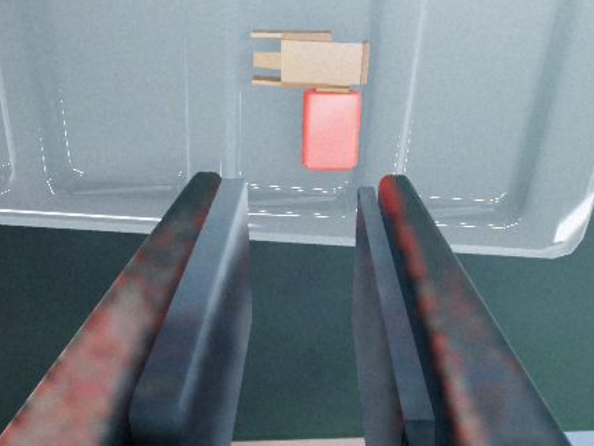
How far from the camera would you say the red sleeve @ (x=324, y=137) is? 82 millimeters
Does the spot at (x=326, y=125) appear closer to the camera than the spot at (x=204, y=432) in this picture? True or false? false
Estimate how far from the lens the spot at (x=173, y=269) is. 51 millimeters
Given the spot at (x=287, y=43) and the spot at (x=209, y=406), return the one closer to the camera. the spot at (x=209, y=406)
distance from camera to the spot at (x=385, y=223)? 67 millimeters
